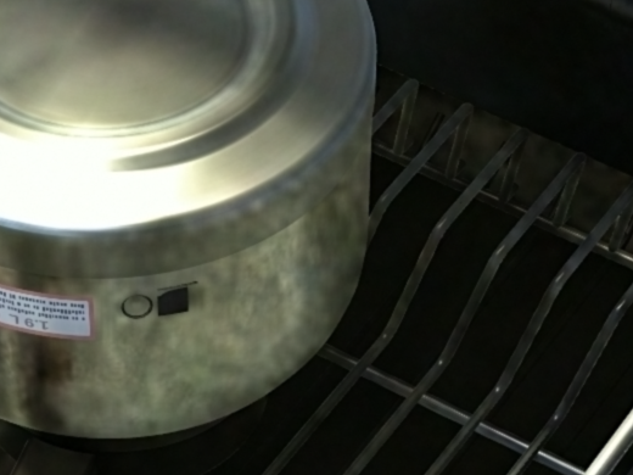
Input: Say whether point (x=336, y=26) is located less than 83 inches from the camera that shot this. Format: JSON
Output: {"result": true}
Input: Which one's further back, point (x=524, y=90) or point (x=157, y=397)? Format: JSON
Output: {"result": "point (x=524, y=90)"}
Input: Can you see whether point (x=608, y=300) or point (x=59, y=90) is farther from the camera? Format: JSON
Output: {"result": "point (x=608, y=300)"}
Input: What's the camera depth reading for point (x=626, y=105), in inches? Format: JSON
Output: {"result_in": 41.9}
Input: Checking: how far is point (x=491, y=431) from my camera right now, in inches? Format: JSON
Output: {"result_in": 39.2}
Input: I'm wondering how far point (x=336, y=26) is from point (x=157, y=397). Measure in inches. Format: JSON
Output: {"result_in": 4.9}
